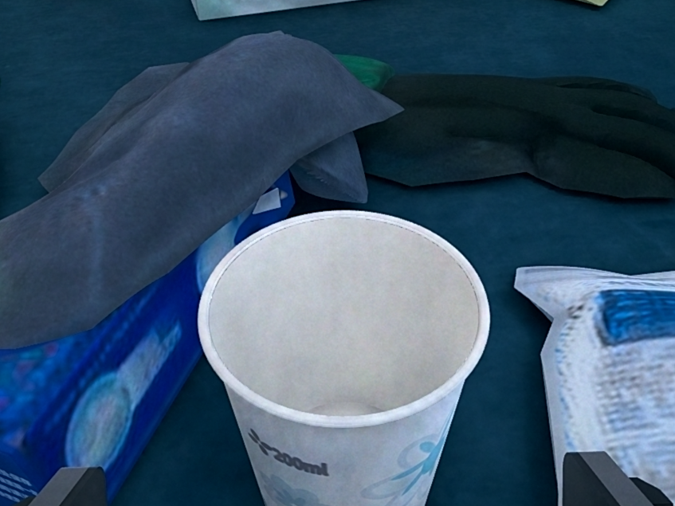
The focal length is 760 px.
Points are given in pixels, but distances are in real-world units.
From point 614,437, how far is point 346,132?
14.9 cm

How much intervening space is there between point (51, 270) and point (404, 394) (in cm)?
11.7

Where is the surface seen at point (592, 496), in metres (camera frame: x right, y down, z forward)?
(0.042, 0.040, 0.127)

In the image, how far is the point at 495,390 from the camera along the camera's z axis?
0.275 meters

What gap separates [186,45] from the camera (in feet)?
1.532

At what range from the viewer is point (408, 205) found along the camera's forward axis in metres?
0.352

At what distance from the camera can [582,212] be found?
34.7 cm

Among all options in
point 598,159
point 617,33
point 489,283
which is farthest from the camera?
point 617,33

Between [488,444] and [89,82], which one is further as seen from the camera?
[89,82]

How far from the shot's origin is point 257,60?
0.276 metres

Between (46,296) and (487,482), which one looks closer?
(46,296)

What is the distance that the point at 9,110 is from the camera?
415 mm

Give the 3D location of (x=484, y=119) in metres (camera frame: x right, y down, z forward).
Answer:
(0.071, -0.064, 0.367)

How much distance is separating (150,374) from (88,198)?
0.061 metres

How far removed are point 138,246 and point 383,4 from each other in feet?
1.081

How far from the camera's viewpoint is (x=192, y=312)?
275 mm

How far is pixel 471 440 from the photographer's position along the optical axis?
0.854 ft
